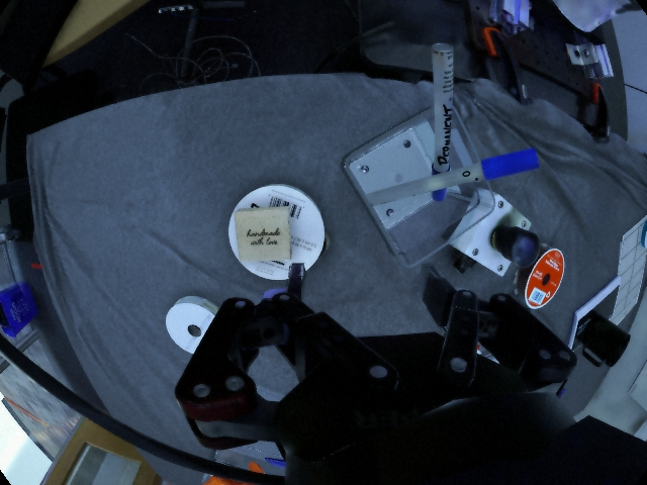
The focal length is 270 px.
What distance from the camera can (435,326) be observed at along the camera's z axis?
34.9 cm

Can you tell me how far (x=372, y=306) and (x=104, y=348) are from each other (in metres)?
0.444

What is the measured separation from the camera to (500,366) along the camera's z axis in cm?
7.4

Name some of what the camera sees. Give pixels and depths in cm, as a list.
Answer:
- black mug (597, 332): 33.9 cm
- permanent marker (442, 132): 18.0 cm
- red ribbon spool (539, 275): 30.9 cm
- tan small wooden stamp (266, 228): 24.8 cm

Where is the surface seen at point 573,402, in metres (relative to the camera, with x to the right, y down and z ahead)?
(0.849, 0.544, 0.526)

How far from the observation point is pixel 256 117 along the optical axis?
10.16 inches

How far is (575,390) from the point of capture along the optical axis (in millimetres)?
497

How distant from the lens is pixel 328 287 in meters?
0.320

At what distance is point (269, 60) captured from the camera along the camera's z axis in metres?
0.837

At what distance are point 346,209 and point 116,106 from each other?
31.0cm

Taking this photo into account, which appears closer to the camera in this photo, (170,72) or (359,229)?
(359,229)

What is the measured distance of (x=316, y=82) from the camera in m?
0.251

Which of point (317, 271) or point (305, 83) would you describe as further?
point (317, 271)

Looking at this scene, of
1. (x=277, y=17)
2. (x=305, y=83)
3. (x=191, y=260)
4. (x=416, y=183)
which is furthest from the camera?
(x=277, y=17)

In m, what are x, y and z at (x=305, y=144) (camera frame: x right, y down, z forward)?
(-0.018, -0.101, 0.270)

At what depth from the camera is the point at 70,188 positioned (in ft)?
0.839

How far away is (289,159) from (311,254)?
0.102 meters

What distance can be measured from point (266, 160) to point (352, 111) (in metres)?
0.104
